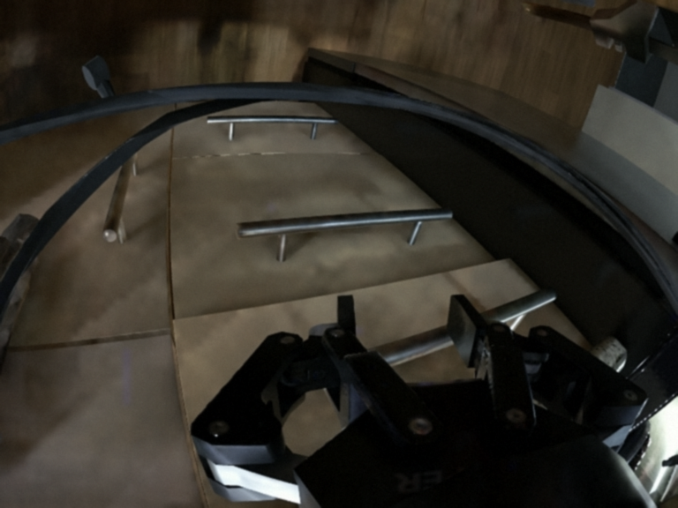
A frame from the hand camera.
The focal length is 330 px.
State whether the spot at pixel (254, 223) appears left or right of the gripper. Left
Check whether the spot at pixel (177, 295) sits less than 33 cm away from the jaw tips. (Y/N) Y
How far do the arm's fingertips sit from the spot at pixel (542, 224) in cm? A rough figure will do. 21 cm
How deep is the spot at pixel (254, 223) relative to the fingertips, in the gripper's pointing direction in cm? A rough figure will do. 8 cm
